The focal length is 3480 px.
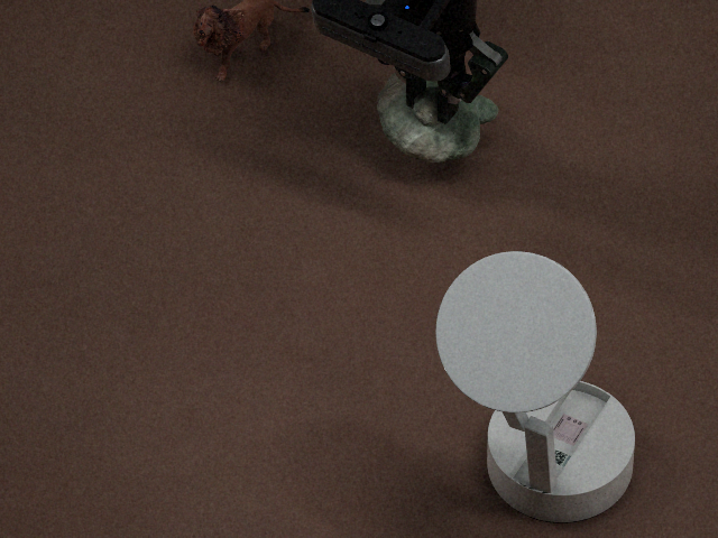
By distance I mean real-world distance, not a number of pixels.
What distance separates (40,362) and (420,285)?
0.323m

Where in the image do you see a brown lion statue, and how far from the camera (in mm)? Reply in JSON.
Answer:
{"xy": [228, 25], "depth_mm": 3023}

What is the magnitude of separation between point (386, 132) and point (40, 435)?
398mm

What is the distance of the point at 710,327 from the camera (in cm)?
287.6

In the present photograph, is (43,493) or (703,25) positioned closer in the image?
(43,493)

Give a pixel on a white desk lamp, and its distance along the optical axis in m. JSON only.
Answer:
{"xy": [527, 348], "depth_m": 2.538}

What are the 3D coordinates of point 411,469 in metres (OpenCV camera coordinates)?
(0.042, 0.161, 2.787)

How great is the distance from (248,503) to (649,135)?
51.9 cm

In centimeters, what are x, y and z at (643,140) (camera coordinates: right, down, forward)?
(24.7, -11.1, 301.2)

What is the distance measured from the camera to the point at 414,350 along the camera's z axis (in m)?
2.866

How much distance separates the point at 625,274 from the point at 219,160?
1.211ft

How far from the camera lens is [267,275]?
9.583 feet

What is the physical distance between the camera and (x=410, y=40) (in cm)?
273.0

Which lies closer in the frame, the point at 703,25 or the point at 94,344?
the point at 94,344

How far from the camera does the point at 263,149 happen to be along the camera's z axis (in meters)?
3.013

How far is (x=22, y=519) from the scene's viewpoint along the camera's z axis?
2.761 m

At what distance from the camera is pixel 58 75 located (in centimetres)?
307.4

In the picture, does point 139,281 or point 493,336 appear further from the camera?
point 139,281

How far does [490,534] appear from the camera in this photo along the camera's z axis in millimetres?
2744
